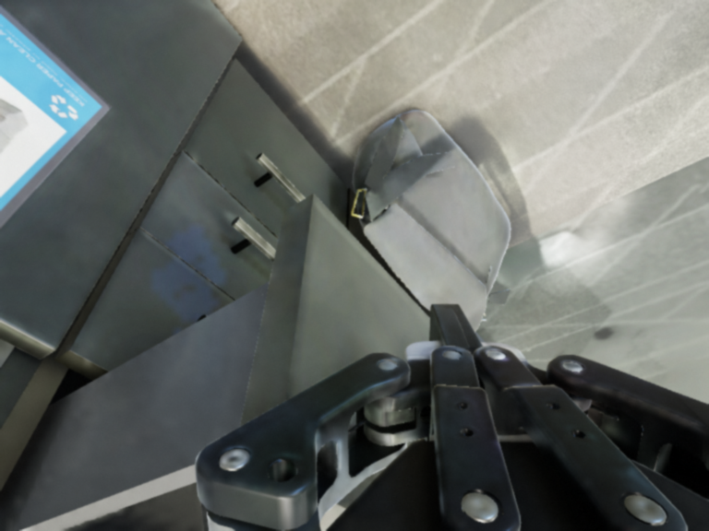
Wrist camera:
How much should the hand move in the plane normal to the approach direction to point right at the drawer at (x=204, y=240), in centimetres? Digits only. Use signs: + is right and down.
-19.7, 4.7
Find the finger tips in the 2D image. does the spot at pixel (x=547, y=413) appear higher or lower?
lower
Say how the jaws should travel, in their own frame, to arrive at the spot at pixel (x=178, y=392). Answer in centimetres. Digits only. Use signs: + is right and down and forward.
-12.2, 5.6, 4.3
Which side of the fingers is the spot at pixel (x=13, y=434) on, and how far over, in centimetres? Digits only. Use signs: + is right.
-25.0
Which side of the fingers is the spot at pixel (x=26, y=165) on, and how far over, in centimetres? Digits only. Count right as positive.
-28.7
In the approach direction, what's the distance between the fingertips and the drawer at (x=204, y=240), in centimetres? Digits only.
31.8
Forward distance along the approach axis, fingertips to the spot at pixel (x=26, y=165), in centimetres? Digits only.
20.0
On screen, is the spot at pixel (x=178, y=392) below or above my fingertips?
below
